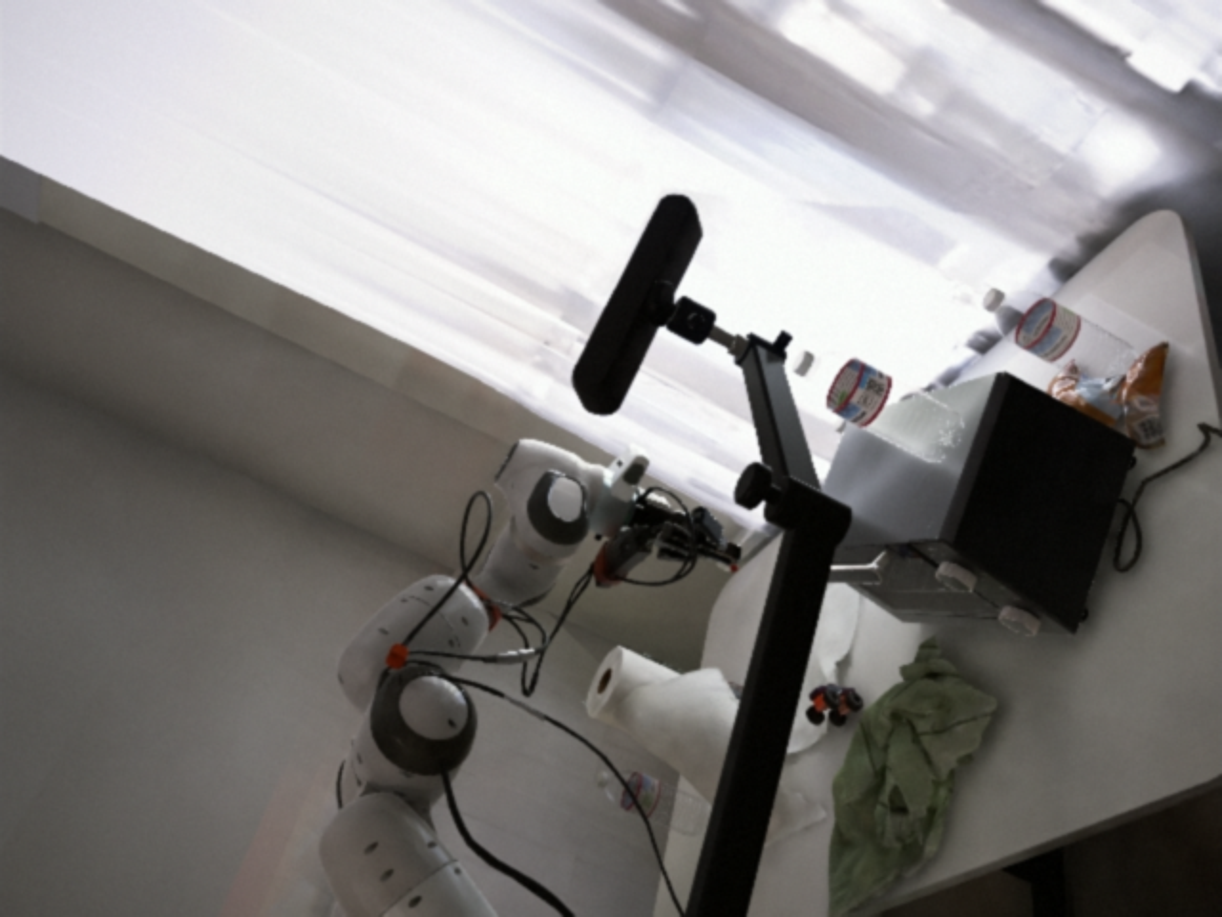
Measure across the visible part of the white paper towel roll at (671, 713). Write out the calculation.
Actual span ~ 15.3 cm
Edge pixels: (646, 748), (705, 668)
Span in pixels = sqrt((705 - 646)**2 + (748 - 668)**2) = 99 px
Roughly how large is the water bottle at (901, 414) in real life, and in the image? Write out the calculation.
Actual span ~ 18.1 cm
Edge pixels: (810, 366), (957, 444)
Span in pixels = sqrt((957 - 810)**2 + (444 - 366)**2) = 166 px
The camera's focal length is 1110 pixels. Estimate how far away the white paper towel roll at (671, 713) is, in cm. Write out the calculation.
Distance from the camera = focal length * actual span / span in pixels = 1110 * 15.3 / 99 = 171.5 cm
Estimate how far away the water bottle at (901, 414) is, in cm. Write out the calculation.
Distance from the camera = focal length * actual span / span in pixels = 1110 * 18.1 / 166 = 121.0 cm
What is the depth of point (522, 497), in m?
1.416
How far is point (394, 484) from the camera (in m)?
2.388
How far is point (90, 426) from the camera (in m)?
2.385
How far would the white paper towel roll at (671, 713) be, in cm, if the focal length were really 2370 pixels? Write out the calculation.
Distance from the camera = focal length * actual span / span in pixels = 2370 * 15.3 / 99 = 366.3 cm
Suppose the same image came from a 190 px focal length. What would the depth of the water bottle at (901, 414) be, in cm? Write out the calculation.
Distance from the camera = focal length * actual span / span in pixels = 190 * 18.1 / 166 = 20.7 cm
